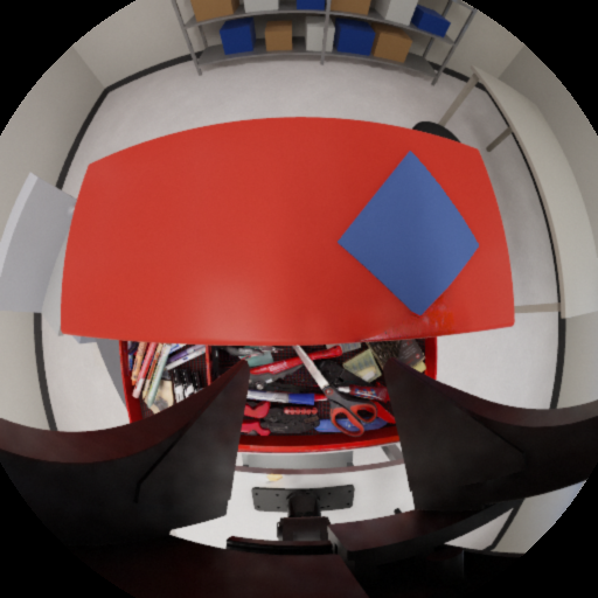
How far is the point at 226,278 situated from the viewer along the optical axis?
0.208 metres

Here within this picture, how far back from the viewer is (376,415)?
32.7cm

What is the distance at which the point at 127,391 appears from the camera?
0.922 ft

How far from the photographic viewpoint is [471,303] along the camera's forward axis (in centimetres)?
21.0

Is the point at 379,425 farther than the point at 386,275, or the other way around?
the point at 379,425

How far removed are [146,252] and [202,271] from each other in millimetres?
74

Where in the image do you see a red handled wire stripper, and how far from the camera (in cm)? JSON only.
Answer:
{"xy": [262, 374], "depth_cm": 34.3}

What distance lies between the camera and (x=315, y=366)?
0.336 metres

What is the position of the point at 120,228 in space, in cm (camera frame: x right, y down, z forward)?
(-20.8, -8.3, 21.1)

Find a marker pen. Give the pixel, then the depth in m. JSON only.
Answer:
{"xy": [305, 398], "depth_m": 0.324}

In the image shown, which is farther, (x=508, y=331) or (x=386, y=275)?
(x=508, y=331)

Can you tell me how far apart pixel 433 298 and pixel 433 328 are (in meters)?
0.030

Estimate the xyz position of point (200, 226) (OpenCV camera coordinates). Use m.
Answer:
(-0.098, -0.072, 0.211)

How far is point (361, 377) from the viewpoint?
0.349 meters

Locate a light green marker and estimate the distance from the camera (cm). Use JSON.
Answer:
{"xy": [162, 361], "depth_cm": 28.9}

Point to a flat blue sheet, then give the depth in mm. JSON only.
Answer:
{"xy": [394, 235], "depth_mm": 211}

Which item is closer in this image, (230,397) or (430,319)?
(230,397)

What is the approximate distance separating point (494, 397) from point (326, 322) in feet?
6.361

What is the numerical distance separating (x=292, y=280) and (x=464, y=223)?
20.9 centimetres

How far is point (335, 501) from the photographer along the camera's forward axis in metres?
0.338

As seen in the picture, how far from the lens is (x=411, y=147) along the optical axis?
22.3 centimetres
